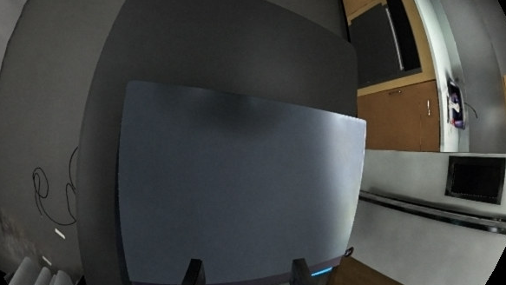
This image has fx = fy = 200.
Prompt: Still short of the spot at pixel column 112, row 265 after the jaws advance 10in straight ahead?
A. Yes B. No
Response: B

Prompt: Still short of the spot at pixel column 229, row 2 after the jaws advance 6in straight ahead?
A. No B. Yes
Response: B

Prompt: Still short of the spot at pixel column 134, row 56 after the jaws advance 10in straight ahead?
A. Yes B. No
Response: B

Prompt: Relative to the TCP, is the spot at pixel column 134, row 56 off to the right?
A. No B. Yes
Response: A

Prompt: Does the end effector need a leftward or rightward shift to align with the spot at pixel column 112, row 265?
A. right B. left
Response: B

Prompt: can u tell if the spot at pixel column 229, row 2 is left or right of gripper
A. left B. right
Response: A

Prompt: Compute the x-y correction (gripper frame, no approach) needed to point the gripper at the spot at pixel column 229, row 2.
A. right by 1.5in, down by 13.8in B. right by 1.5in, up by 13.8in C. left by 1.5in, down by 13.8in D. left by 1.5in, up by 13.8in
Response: D

